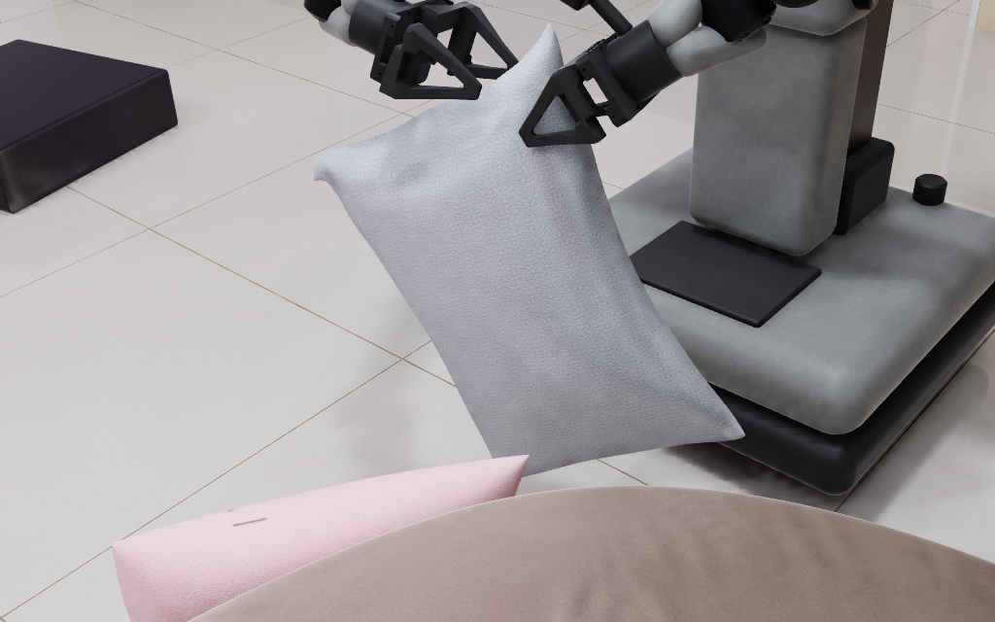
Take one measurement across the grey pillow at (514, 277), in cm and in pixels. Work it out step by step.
Real size ~ 39.2 cm
Endpoints: (434, 106), (600, 458)
Size in pixels = sqrt((600 - 434)**2 + (458 - 106)**2) = 389 px
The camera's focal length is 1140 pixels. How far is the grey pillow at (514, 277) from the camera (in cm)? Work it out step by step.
Distance = focal length * real size / size in pixels = 1140 * 39.2 / 389 = 114.9 cm
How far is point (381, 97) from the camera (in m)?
2.362
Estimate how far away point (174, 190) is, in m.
2.034
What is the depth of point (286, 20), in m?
2.782
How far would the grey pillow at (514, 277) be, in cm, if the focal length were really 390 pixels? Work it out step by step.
Distance = focal length * real size / size in pixels = 390 * 39.2 / 389 = 39.3 cm
